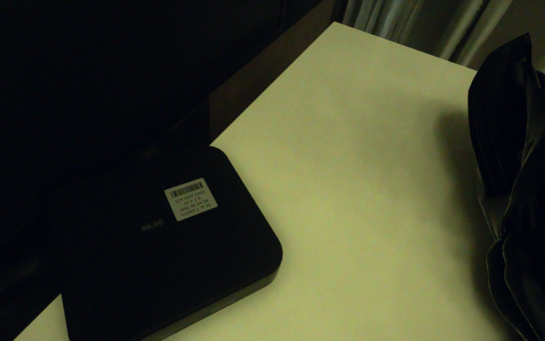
Could you check which is nearer to the camera, the black box at (194, 249) or the spot at pixel (268, 217)?
Answer:
The black box at (194, 249).
Can you tell how far the spot at pixel (336, 203) is from the camera?
Answer:
244mm.
quick check: the spot at pixel (380, 206) or the spot at pixel (61, 257) closer to cam?
Answer:
The spot at pixel (61, 257).
what depth is the spot at pixel (466, 300) at
Answer:
207mm.
Checking: how far is the spot at pixel (470, 246) from my camera right now?
Answer:
234mm.
